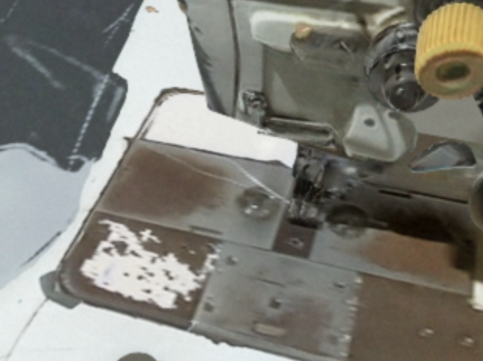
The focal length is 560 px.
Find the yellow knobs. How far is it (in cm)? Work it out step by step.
Position in the image: (457, 61)
Edges: (451, 99), (460, 3)
Span in pixels = √((460 − 451)² + (99 − 3)²) = 96 px
True span ≈ 2.5 cm
Distance = focal length × true span / span in pixels = 560 × 2.5 / 96 = 14.6 cm
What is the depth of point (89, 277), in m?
0.305
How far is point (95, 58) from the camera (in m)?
0.435
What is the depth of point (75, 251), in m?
0.317
